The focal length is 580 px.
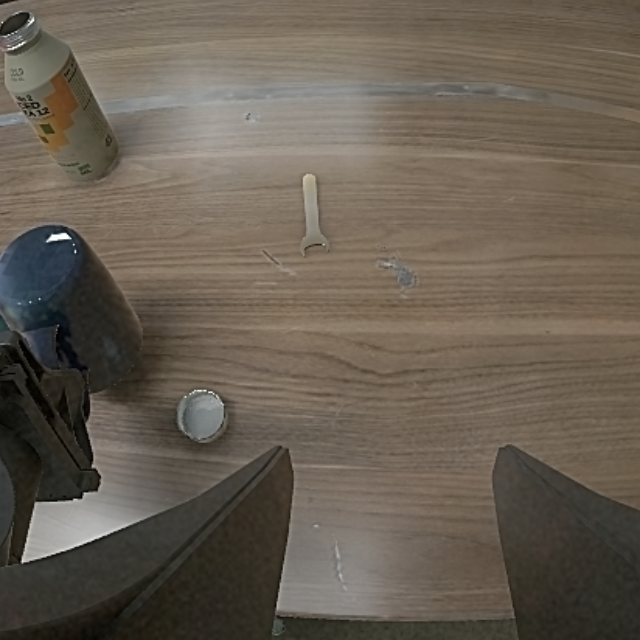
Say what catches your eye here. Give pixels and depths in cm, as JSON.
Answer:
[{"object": "bottle", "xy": [69, 140], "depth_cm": 48.0}]

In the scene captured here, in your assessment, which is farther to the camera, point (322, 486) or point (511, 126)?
point (511, 126)

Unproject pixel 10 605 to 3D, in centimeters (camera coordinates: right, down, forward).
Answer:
(-2.3, 2.1, 3.5)

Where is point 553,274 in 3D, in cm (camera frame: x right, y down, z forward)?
(19.2, -3.7, 44.9)

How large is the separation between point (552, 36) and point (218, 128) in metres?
0.39

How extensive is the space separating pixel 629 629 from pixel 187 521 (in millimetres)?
51

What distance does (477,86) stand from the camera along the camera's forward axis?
540mm

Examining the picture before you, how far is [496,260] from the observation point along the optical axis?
459 mm

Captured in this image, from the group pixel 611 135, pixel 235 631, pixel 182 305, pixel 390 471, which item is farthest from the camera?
pixel 611 135

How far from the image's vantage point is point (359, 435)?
1.358ft

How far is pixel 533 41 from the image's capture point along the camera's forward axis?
56.5 cm

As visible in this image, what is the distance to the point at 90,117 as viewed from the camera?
48.2 centimetres

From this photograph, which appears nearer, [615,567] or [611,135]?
[615,567]

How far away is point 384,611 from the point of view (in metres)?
0.36

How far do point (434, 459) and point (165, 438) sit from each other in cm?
20.1

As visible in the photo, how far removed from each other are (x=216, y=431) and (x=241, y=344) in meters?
0.07

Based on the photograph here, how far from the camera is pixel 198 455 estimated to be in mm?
419

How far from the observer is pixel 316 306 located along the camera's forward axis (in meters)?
0.46
